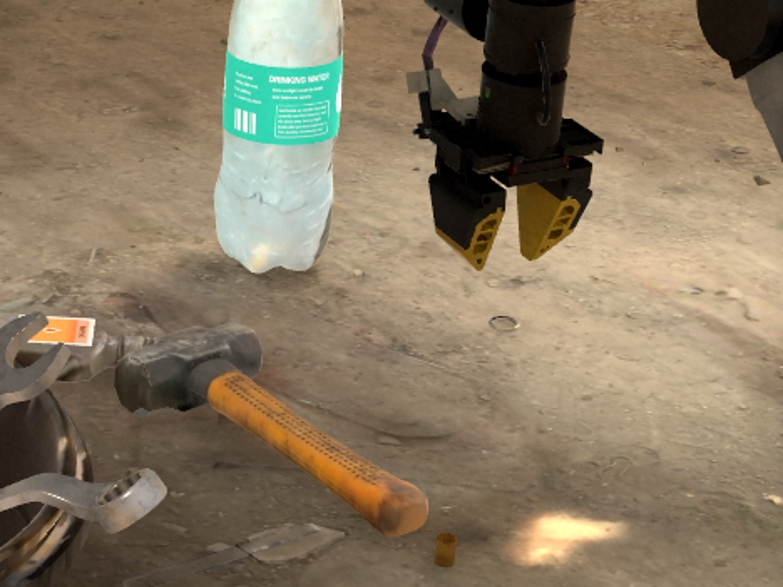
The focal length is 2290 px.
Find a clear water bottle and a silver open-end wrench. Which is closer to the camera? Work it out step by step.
Clear water bottle: pixel (281, 166), depth ≈ 164.2 cm
Silver open-end wrench: pixel (0, 373), depth ≈ 119.7 cm
Compare the depths: 119.7 < 164.2
Closer to the camera: silver open-end wrench
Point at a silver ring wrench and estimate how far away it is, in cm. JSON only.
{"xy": [62, 490], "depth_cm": 108.2}
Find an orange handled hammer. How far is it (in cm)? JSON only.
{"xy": [218, 382], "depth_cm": 145.8}
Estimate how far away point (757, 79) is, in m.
1.27
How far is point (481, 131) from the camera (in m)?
1.55
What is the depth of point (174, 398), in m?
1.47
